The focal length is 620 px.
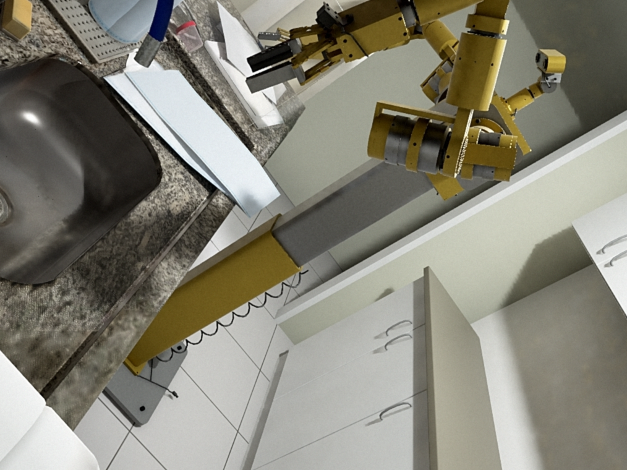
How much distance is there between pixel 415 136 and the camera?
0.943m

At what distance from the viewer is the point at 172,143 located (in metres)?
1.255

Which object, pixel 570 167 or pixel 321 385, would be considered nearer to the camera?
pixel 321 385

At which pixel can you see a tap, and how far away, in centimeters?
[141,55], 82.6 centimeters

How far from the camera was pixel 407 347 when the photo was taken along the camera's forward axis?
7.556ft

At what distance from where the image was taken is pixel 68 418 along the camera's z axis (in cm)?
69.8

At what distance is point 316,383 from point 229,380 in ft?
1.247

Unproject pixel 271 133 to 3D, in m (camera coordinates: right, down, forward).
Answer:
(-0.119, -0.287, 1.755)

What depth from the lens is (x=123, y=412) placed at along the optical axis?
2025 mm

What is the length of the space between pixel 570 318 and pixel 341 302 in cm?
106.3

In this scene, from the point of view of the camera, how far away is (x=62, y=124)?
120.5 cm

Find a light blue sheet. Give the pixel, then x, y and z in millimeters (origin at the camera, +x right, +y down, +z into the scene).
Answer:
(257, 186), at (-132, -114, 1456)

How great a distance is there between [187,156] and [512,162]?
0.650 m

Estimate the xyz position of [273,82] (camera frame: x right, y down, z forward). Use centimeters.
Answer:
(-5.6, -21.6, 87.4)

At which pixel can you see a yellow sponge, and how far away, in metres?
(14, 20), 0.982 metres

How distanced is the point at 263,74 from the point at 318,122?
10.427ft

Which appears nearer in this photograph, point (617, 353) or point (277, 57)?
point (277, 57)

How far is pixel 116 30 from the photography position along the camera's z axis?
1.278 m

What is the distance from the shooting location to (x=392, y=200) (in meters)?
1.739
